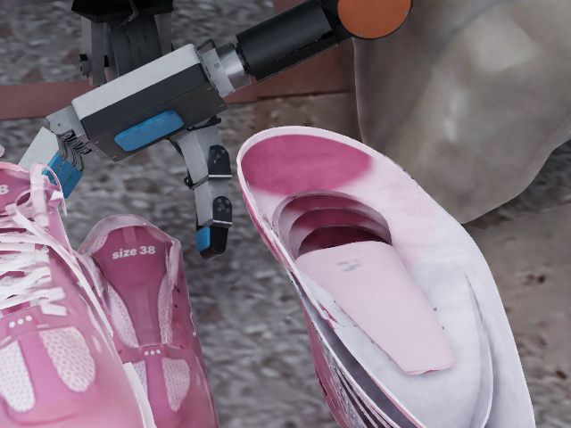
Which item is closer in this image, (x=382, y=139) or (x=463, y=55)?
(x=463, y=55)

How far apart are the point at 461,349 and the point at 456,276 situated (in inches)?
2.13

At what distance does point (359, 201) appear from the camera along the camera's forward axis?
1316mm

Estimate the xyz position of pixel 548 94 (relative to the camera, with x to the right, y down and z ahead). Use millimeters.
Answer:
(231, -105, 1545)

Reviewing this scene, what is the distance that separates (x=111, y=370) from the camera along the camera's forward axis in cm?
98.9

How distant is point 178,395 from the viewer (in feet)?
4.730

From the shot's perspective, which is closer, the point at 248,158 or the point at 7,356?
the point at 7,356

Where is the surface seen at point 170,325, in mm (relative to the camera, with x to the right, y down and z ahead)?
(-96, 94, 1477)

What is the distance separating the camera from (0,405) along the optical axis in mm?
961

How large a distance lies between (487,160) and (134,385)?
647mm

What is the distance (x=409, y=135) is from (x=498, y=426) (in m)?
0.470

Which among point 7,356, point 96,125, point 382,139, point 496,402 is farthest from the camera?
point 382,139

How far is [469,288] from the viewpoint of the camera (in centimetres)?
124.7

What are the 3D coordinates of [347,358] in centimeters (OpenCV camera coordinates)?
(4.4, 10.2, 124.1)

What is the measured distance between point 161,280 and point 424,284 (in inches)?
11.57

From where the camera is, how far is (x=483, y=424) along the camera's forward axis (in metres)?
1.184

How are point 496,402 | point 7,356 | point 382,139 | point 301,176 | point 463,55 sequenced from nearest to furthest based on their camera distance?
point 7,356 < point 496,402 < point 301,176 < point 463,55 < point 382,139

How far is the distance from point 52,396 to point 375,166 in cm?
41.0

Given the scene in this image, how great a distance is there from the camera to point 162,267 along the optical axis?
4.931 feet

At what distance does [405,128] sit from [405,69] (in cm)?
6.2

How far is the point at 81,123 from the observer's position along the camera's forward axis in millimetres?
1472

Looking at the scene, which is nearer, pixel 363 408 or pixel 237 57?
pixel 363 408

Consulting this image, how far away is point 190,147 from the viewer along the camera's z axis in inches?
62.07
